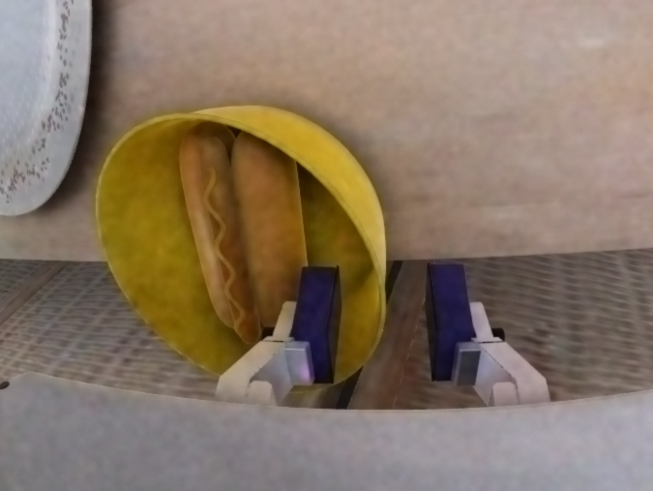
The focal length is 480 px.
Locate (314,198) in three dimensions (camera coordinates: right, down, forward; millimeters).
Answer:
(-5, -19, 191)

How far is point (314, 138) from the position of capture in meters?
0.154

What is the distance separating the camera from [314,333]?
0.127 metres

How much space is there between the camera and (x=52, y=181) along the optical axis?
22.1 cm

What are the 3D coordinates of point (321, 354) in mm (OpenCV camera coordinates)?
(-2, 30, 131)

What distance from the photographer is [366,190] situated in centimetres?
16.2

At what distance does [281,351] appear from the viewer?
0.412 feet

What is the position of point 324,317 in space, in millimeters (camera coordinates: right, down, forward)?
(-1, 20, 132)

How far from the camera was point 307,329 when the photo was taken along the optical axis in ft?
0.421

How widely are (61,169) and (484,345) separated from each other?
0.208 m

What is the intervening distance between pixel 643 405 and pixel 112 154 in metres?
0.175

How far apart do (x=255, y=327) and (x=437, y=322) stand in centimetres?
9.6

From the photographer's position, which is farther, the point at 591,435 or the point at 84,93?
the point at 84,93

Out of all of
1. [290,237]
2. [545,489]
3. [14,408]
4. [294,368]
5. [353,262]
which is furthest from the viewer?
[353,262]

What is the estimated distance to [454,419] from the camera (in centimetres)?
9.0

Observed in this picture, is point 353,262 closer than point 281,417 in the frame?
No

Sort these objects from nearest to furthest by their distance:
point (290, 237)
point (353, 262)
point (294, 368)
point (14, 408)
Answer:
point (14, 408)
point (294, 368)
point (290, 237)
point (353, 262)

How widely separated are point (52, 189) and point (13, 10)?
99mm

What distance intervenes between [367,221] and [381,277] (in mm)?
18

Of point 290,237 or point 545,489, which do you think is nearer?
point 545,489

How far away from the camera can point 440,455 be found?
0.272 ft

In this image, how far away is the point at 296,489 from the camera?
8.0 centimetres

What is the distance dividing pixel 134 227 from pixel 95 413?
4.57 inches
